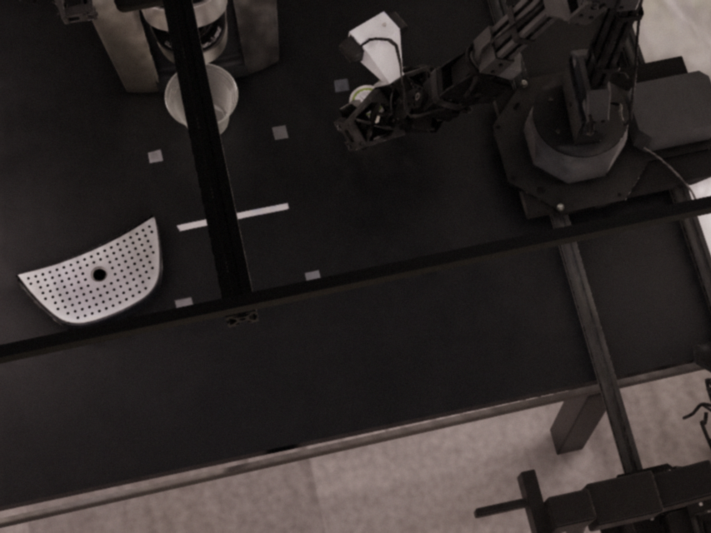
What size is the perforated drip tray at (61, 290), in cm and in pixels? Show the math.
Real size ≈ 15.9 cm
Edge pixels: (42, 304), (160, 254)
Apparent size = √((160 - 42)² + (304 - 254)²) = 128 px
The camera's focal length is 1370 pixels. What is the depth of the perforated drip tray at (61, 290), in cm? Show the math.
Distance from the camera = focal length · real size / apparent size = 1370 · 15.9 / 128 = 170.2 cm
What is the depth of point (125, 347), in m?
1.741
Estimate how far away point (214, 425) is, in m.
1.710
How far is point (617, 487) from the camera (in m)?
1.406
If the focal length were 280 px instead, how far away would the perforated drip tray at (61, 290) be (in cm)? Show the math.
Distance from the camera = focal length · real size / apparent size = 280 · 15.9 / 128 = 34.8 cm
